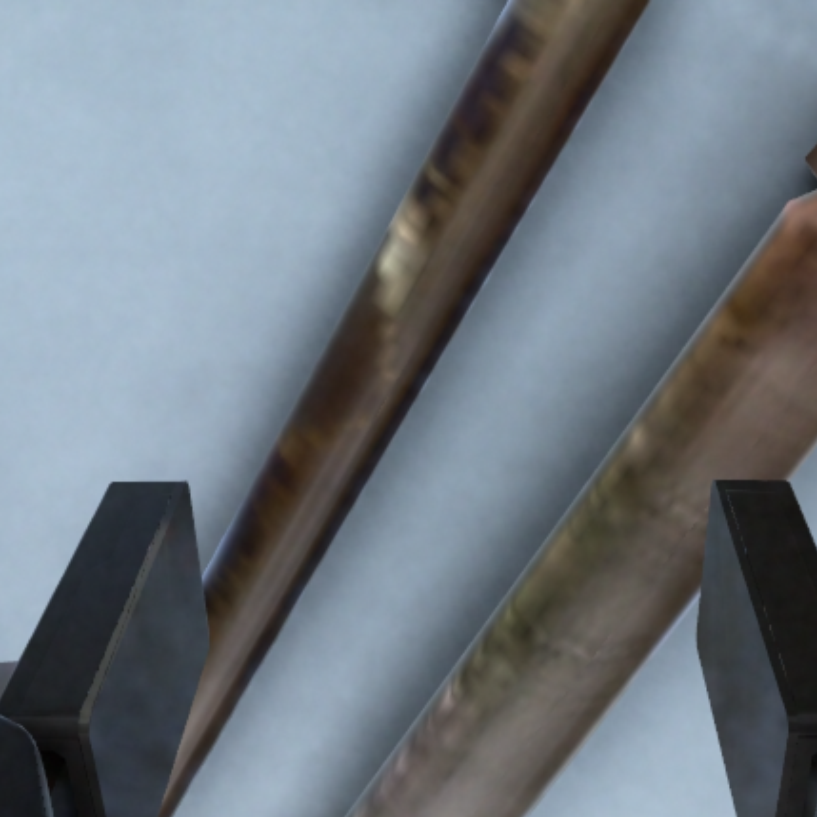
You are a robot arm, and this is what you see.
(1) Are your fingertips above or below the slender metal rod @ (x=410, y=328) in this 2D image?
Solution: below
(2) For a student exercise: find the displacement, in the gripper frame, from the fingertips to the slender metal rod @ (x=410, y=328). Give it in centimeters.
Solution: 0.6 left, 1.0 up and 3.3 forward
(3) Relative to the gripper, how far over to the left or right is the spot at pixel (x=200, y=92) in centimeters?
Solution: 3.3 left
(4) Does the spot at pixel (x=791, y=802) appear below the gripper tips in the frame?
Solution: yes
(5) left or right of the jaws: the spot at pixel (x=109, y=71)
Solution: left
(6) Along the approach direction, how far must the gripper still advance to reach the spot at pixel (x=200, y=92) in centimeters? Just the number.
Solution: 4.7
